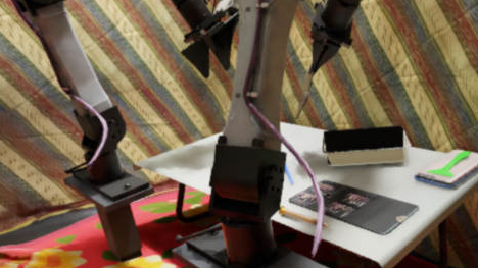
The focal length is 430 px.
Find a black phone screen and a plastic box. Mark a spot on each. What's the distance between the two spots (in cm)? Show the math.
Black phone screen: at (369, 137), depth ≈ 83.5 cm
Plastic box: at (400, 153), depth ≈ 83.8 cm
Gap across the image ≈ 7.0 cm
Depth gap = 83.8 - 83.5 = 0.3 cm
Straight-line distance = sqrt(gap across the image^2 + depth gap^2) = sqrt(7.0^2 + 0.3^2) = 7.0 cm
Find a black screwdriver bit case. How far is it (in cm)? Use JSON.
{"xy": [384, 218], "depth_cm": 65.5}
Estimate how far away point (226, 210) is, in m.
0.53
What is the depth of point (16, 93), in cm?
100.5
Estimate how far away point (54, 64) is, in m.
0.75
